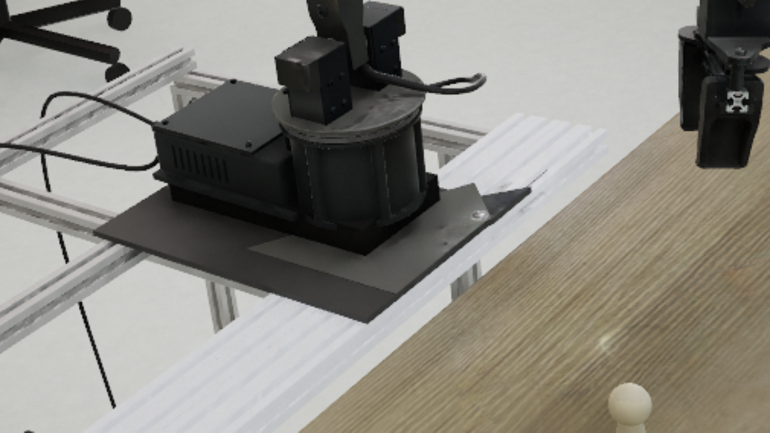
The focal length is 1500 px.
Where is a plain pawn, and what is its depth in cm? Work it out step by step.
Position in the image: (633, 410)
Endpoints: (608, 407), (650, 407)
Apparent size = 650 - 608 = 42 px
Actual size ≈ 2.0 cm
Distance from the camera = focal length * actual size / apparent size = 1500 * 2.0 / 42 = 71.4 cm
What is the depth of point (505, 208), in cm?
101.5
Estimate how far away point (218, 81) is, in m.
1.349
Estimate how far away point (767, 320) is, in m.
0.851
